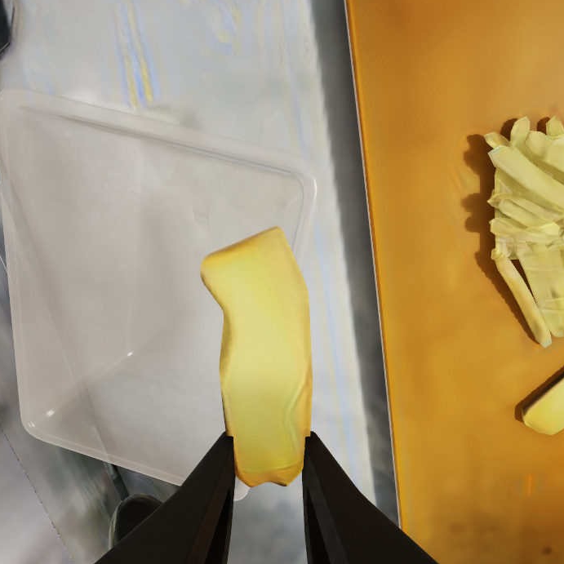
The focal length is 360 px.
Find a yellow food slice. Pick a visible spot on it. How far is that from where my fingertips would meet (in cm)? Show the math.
Where the fingertips would meet: at (269, 449), depth ≈ 10.5 cm
Yellow food slice: at (273, 329), depth ≈ 8.3 cm
Ahead = object depth − fingertip depth = 8.3 − 10.5 = -2.2 cm
Right of the fingertips ≈ 0.2 cm
Down from the fingertips ≈ -3.6 cm
Distance = √(ahead² + right² + down²) = √((-2.2)² + 0.2² + (-3.6)²) = 4.2 cm
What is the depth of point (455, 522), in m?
0.217
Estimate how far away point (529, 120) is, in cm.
13.9
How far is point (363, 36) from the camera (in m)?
0.139
